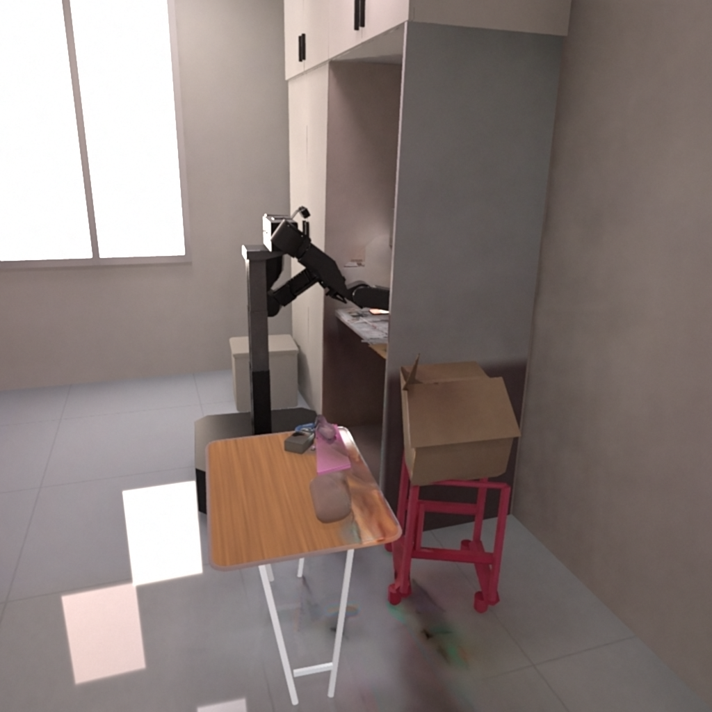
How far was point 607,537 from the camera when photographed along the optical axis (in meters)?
2.098

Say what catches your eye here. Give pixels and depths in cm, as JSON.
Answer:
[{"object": "dark grey rectangular block", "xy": [299, 444], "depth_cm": 203.7}, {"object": "red stool", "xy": [471, 555], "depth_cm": 203.9}, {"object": "cardboard carton", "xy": [462, 411], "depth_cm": 194.2}]

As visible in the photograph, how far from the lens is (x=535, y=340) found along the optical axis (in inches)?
94.51

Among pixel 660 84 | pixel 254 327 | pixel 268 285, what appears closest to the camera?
pixel 660 84

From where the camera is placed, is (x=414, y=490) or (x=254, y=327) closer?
(x=414, y=490)

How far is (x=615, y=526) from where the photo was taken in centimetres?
205.3

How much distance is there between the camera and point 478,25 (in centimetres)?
196.0

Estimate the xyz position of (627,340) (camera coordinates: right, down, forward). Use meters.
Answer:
(0.868, -0.050, 1.928)

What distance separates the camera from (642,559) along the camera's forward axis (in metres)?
1.947

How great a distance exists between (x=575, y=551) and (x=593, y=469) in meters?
0.359

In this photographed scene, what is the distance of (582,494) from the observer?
2205mm

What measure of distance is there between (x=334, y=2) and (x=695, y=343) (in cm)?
198.9

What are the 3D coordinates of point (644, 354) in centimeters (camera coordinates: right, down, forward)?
(89.3, -0.5, 186.4)

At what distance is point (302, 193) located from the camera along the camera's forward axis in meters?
3.409

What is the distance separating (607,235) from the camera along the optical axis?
6.474 feet

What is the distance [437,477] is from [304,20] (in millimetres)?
2365

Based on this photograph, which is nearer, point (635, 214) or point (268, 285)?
point (635, 214)

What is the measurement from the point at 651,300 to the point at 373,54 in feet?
5.039
